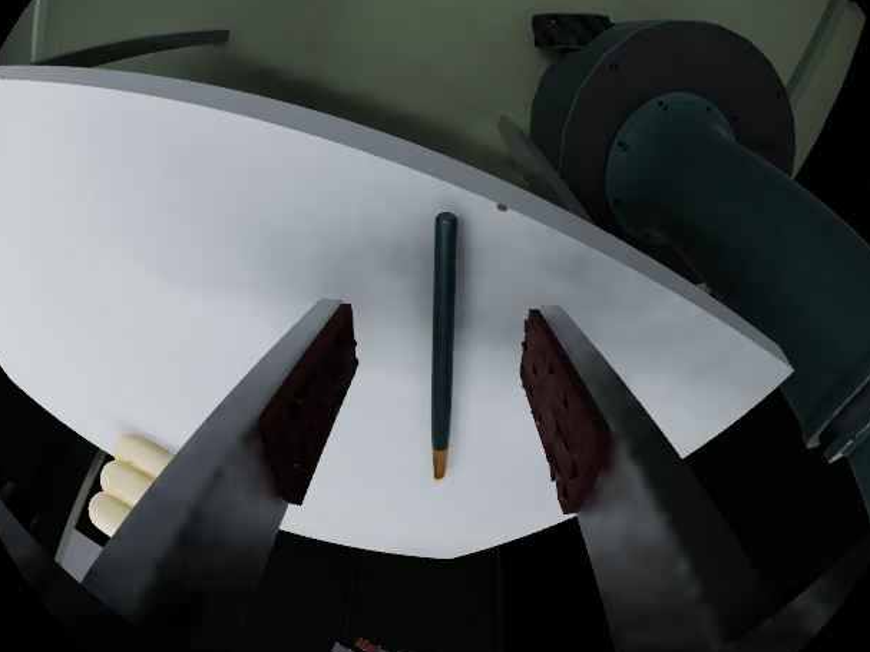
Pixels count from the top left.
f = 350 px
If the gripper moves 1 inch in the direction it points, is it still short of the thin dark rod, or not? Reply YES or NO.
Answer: NO
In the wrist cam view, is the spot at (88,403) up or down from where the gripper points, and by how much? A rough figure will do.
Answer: 5 inches down
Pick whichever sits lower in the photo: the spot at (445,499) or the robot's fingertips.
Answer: the spot at (445,499)
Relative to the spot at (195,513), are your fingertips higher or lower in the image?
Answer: higher
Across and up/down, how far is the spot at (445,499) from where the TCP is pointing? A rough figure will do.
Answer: 0 inches right; 6 inches down
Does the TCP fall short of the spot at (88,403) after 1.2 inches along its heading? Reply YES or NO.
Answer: YES
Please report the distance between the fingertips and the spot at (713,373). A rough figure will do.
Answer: roughly 5 inches
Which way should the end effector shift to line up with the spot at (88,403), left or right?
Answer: left
